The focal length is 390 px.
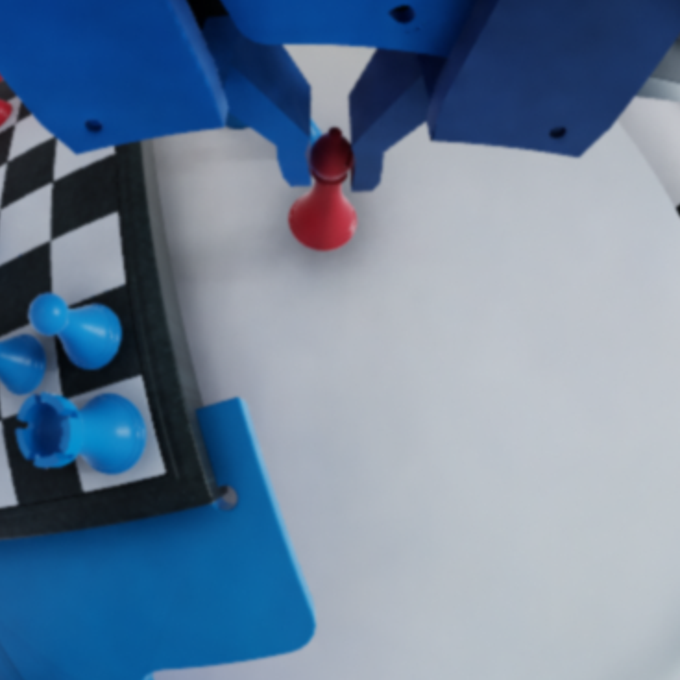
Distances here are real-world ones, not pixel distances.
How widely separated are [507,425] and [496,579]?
4.2cm

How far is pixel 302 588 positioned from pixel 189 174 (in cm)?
11.7

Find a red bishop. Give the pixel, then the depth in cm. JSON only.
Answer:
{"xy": [324, 217], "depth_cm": 8.4}

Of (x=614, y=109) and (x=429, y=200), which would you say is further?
(x=429, y=200)

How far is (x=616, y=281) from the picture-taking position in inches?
4.25

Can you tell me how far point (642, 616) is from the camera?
8.1 centimetres

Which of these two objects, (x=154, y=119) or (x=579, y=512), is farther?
(x=579, y=512)

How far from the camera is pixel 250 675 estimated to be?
0.073 m

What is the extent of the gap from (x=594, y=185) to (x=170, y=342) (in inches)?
5.98

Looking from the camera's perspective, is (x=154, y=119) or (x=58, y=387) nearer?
(x=154, y=119)

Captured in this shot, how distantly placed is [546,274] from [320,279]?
0.069 meters

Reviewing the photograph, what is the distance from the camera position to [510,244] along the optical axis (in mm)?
107

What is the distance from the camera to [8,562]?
65 mm

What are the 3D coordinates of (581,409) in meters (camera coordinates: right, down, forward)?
(0.070, 0.020, 0.096)

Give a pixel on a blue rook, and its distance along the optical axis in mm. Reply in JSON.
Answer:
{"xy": [122, 438], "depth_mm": 64}

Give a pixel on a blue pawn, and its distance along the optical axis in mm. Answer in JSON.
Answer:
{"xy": [23, 357], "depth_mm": 65}

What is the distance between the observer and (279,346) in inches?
3.72

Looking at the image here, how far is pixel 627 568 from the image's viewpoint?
85 mm

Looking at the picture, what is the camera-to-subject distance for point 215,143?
109 millimetres

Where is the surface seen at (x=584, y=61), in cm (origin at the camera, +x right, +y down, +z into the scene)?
(2.1, -2.3, 2.2)
